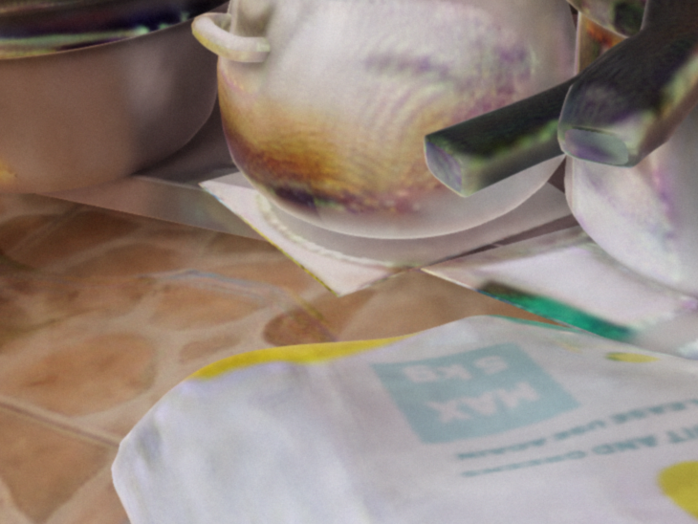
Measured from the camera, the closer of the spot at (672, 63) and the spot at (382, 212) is the spot at (672, 63).
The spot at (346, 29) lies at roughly 57.6 cm from the camera.
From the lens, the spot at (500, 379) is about 49.8 cm away.
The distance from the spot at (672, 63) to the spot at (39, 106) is 45.0 cm.
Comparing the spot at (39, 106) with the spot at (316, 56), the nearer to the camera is the spot at (316, 56).
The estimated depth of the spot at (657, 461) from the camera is 42.1 cm.
